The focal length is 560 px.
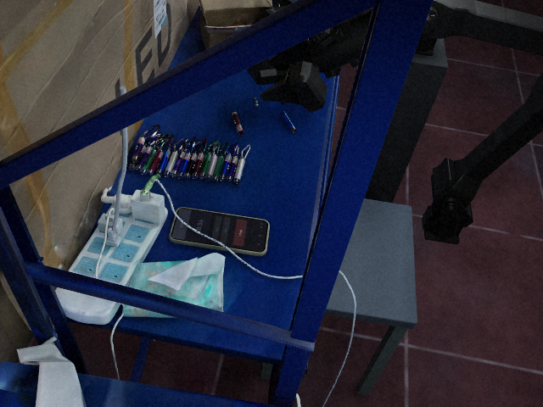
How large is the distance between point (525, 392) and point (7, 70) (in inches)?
71.81

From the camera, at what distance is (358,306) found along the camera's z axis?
55.12 inches

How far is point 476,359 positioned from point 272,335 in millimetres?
1427

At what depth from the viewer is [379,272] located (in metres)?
1.473

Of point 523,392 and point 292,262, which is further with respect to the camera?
point 523,392

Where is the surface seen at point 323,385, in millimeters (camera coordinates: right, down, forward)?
(165, 576, 1778)

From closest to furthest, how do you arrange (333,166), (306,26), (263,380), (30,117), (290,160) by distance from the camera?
(306,26) → (333,166) → (30,117) → (290,160) → (263,380)

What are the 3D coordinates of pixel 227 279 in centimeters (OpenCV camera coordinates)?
(-7.4, 12.8, 94.5)

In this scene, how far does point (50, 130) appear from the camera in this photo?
748 mm

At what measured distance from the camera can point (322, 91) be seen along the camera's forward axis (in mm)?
777

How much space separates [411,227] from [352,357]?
20.85 inches

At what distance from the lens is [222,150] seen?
114.6cm

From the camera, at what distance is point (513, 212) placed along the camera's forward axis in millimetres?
2366

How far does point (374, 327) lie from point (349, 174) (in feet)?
5.117

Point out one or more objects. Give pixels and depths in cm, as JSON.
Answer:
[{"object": "white charger", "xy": [142, 209], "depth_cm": 93.8}, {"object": "silver pointer", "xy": [170, 166], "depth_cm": 108.4}, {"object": "white sheet", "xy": [55, 376], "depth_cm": 75.6}, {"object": "phone", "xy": [250, 241], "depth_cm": 99.0}]

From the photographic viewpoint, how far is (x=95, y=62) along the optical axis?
862 millimetres

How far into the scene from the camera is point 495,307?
204.3 cm

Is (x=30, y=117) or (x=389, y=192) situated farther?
(x=389, y=192)
